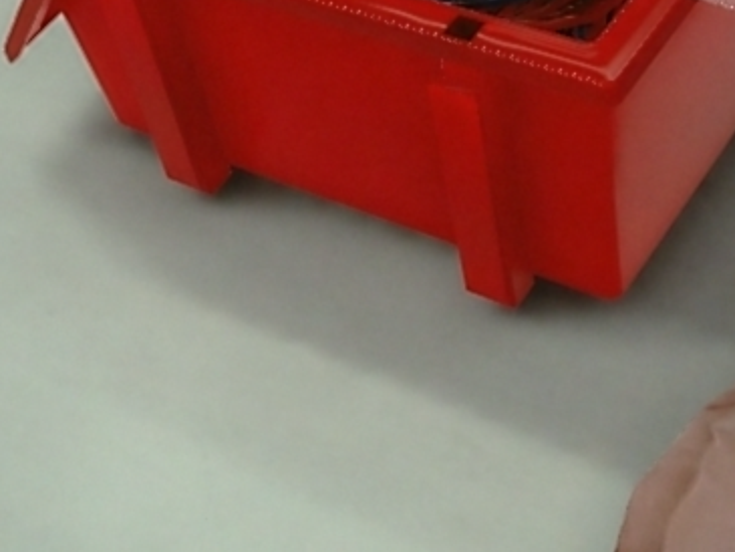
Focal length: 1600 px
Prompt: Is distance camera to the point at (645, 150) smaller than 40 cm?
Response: Yes.

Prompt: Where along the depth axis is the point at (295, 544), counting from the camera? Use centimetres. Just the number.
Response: 33.2

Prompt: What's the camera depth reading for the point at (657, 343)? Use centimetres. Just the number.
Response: 35.1

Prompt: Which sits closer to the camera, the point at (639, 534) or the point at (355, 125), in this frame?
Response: point at (639, 534)

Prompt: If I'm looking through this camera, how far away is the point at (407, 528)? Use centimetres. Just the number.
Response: 33.0

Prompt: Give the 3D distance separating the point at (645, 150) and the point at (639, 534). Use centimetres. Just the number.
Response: 9.1

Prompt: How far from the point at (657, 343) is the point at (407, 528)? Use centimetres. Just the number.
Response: 7.0

